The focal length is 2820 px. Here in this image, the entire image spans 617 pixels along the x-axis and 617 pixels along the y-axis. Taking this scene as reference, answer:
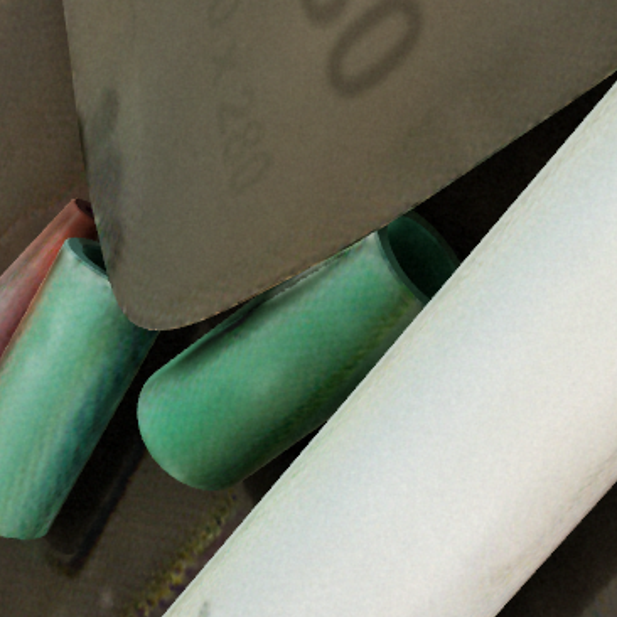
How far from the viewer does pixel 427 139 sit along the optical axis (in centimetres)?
38.2

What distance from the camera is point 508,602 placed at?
1.260 feet

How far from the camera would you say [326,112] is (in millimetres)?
392

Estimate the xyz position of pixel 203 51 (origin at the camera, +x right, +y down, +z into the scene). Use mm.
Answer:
(-16, -38, 415)

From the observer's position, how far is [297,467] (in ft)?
1.22

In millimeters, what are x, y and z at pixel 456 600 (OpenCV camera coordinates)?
(19, 37, 363)

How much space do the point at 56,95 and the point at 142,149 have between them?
0.141ft

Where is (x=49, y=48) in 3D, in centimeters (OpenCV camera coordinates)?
(-4.3, -4.3, 46.3)

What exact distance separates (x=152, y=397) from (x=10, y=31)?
0.301ft

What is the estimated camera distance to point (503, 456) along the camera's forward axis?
35.3 cm

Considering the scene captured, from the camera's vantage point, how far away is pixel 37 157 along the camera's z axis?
46.0 cm

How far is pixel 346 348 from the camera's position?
15.29 inches

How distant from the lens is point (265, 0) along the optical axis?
0.41 meters

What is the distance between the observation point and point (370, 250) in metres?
0.38
